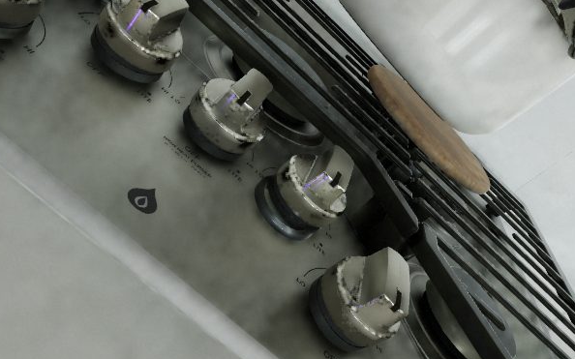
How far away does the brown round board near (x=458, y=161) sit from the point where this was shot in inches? Seen from the camera, the brown round board near (x=458, y=161) lies at a depth of 17.9 inches.
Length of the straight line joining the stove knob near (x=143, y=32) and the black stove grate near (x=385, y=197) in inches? Taking depth into account, the stove knob near (x=143, y=32) and the black stove grate near (x=385, y=197) are 6.9 inches apart.
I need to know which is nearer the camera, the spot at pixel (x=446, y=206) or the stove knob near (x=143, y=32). Between the spot at pixel (x=446, y=206) and the stove knob near (x=143, y=32), the one that comes first in depth is the stove knob near (x=143, y=32).
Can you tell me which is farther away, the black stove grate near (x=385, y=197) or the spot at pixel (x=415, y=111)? Comparing the black stove grate near (x=385, y=197) with the spot at pixel (x=415, y=111), the object at greater depth is the spot at pixel (x=415, y=111).
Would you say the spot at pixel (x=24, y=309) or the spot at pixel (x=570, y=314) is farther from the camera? Measured from the camera, the farther of the spot at pixel (x=24, y=309) and the spot at pixel (x=570, y=314) is the spot at pixel (x=570, y=314).
